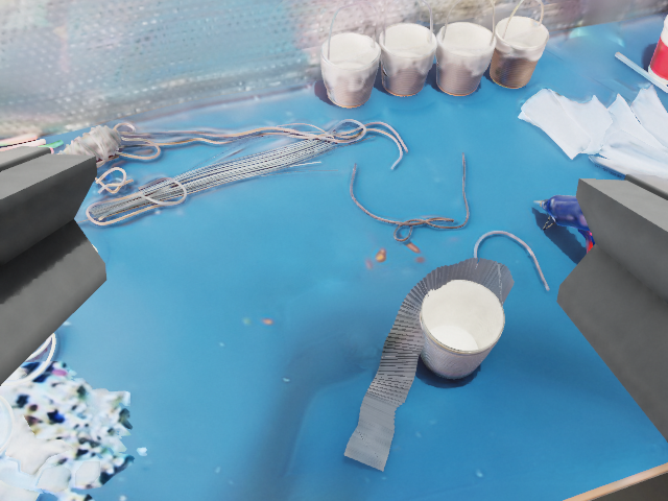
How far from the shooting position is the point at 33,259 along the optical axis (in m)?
0.084

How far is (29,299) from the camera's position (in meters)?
0.079

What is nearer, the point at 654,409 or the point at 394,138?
the point at 654,409

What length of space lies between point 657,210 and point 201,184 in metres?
0.658

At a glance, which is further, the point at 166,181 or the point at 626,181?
the point at 166,181

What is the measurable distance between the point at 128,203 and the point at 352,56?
13.57 inches

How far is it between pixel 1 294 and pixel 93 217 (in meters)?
0.639

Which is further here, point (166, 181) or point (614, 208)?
point (166, 181)

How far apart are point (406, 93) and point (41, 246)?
0.753 meters

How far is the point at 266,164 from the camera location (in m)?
0.722

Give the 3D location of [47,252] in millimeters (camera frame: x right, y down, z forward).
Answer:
(-42, 0, 87)

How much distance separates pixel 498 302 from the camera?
531 mm

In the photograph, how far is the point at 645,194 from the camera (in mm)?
85

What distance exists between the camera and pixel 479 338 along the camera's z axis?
0.574 metres

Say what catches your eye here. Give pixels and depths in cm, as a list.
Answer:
- basket (477, 45): 80.0 cm
- white paper cup (461, 324): 58.6 cm
- grey pleated strip (376, 403): 54.2 cm

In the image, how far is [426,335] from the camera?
520 mm

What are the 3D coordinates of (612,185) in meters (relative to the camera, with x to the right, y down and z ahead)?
(0.041, -0.010, 0.090)

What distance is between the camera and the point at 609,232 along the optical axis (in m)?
0.086
